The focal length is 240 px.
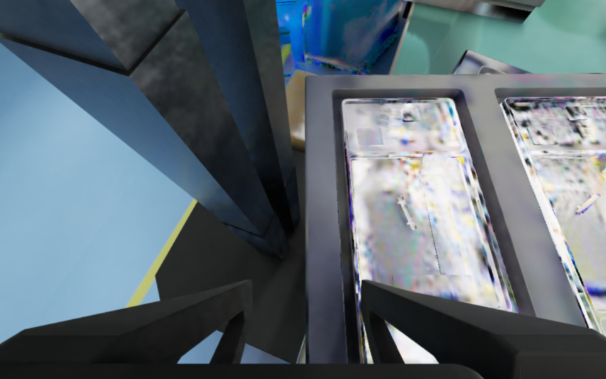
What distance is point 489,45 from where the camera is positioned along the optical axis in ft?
1.234

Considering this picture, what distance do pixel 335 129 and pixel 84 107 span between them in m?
0.158

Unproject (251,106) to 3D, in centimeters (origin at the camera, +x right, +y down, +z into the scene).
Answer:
(-5.3, -8.5, 25.0)

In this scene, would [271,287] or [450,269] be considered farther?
[271,287]

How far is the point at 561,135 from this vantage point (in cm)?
14.8

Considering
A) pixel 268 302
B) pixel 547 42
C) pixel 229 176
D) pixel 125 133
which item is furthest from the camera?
pixel 268 302

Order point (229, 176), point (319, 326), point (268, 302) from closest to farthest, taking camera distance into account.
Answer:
point (319, 326)
point (229, 176)
point (268, 302)

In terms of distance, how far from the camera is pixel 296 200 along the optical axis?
58.3 centimetres

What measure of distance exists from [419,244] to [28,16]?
0.632ft

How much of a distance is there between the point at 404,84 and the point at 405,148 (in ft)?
0.157

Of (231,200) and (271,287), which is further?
(271,287)

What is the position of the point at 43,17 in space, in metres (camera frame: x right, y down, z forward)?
(-0.095, -0.063, 0.089)

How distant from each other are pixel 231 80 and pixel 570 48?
51.8cm

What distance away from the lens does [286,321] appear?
2.161 ft

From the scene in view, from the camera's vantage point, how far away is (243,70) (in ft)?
0.680

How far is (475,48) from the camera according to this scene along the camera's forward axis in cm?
37.4

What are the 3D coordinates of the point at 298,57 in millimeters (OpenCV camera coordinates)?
(-19, -602, 1097)

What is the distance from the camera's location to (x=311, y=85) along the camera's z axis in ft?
0.529

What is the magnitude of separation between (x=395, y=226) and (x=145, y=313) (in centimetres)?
11.5

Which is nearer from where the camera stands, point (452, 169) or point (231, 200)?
point (452, 169)

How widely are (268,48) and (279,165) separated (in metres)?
0.172

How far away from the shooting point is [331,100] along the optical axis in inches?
6.14

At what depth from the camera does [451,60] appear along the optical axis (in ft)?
1.198
